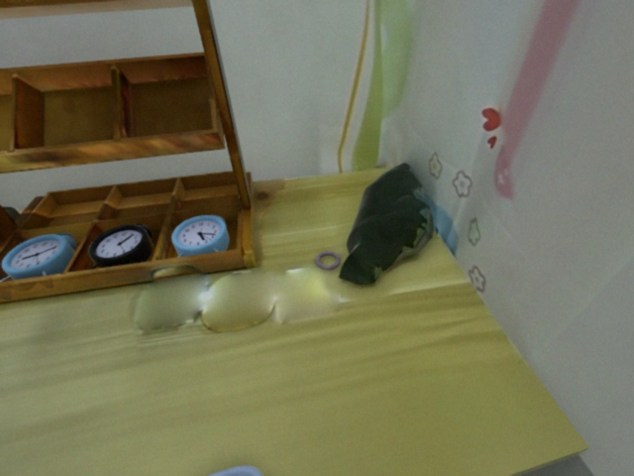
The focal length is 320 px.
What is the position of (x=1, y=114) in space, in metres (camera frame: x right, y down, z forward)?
(-0.460, -0.180, 0.468)

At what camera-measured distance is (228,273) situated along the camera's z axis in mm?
520

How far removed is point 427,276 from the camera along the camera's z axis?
499 millimetres

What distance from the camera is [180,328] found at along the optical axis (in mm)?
446

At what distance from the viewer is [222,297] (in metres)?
0.483

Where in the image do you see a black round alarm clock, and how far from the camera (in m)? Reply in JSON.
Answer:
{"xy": [127, 243], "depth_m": 0.525}

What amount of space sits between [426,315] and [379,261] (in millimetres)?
101

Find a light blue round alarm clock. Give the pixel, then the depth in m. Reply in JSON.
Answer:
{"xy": [202, 239], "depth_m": 0.525}

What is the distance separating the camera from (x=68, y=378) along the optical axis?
0.399m

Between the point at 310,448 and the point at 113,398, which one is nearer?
the point at 310,448

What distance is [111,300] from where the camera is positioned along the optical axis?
19.18 inches

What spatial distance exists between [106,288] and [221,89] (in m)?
0.353

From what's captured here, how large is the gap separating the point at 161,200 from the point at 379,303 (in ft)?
1.620

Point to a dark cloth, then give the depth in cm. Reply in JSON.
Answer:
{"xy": [384, 217], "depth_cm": 50.2}

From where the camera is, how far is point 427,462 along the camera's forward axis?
319 mm

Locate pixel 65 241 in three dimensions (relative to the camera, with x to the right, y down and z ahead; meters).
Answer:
(-0.412, 0.006, 0.527)

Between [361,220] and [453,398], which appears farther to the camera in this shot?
[361,220]

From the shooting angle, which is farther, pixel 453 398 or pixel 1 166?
pixel 1 166

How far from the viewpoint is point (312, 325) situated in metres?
0.441

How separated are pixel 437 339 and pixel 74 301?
531 mm
